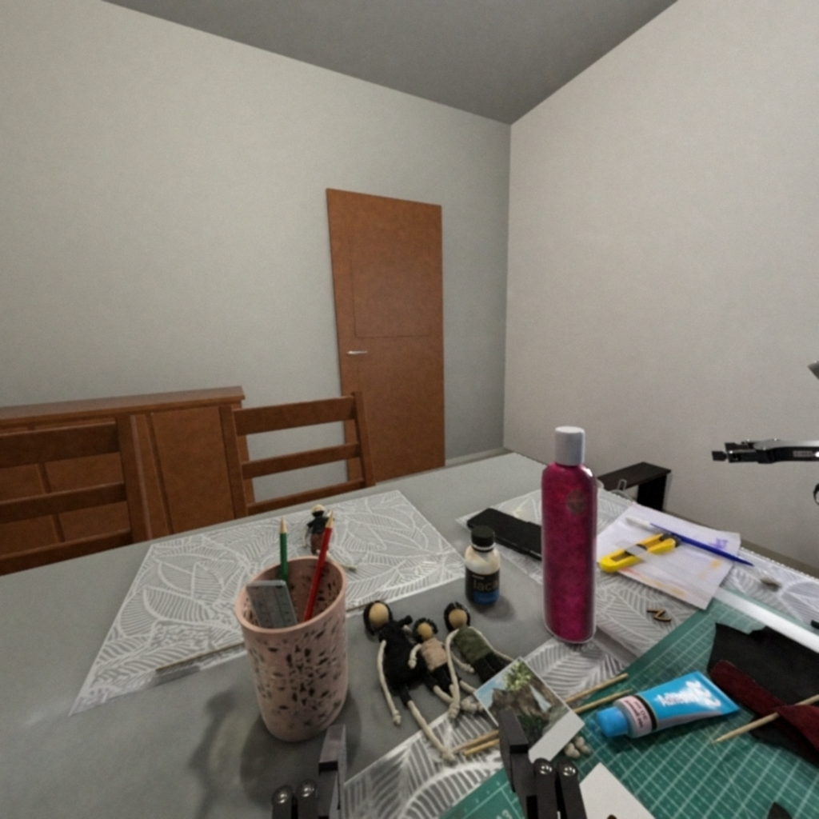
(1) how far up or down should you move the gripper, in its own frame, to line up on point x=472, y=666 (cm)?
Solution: 10.5 centimeters down
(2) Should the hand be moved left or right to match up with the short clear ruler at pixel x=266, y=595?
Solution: Left
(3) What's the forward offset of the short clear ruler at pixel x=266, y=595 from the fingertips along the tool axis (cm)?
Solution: Around 11.0 centimeters
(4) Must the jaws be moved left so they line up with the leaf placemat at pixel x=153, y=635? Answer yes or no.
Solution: Yes
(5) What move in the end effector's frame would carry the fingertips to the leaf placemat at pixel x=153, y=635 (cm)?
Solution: 29.7 centimeters left, 10.7 centimeters down, 27.7 centimeters forward
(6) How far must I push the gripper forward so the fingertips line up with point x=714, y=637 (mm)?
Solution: Around 218 millimeters
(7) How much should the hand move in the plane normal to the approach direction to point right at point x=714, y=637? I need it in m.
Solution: 0.328 meters right, 0.088 meters down
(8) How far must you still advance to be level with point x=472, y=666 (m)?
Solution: Around 0.208 meters
